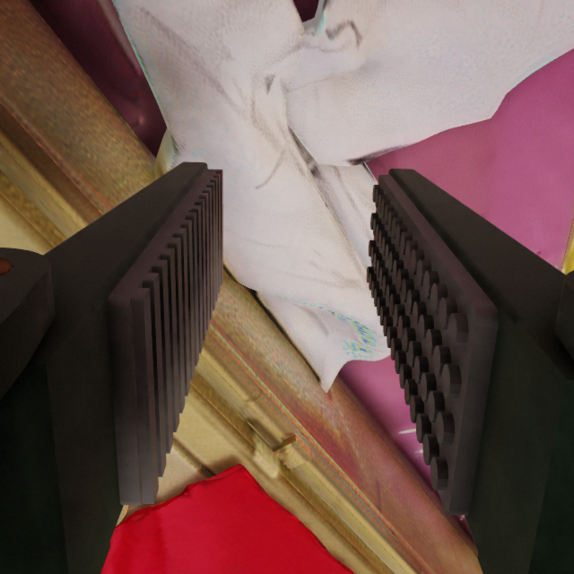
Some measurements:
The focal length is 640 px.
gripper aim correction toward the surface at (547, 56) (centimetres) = right: 8.4, then up: 3.0
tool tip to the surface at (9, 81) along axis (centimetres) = 4.2
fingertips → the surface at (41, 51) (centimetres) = 10.6
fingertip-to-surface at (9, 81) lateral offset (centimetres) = left: 6.7
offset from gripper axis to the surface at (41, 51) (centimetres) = left: 7.0, then up: 3.2
